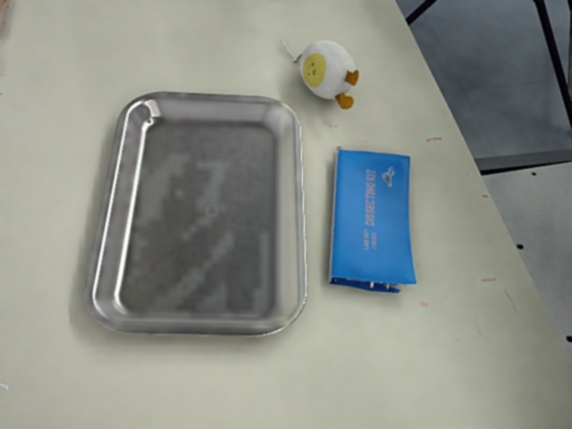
camera-to-surgical instrument pack @ (x=380, y=195) distance = 66 cm
distance from the point at (x=261, y=121) to the metal tray @ (x=203, y=247) = 19 cm
the metal tray @ (x=203, y=247) range from camera = 62 cm
camera range to the point at (x=441, y=5) = 212 cm
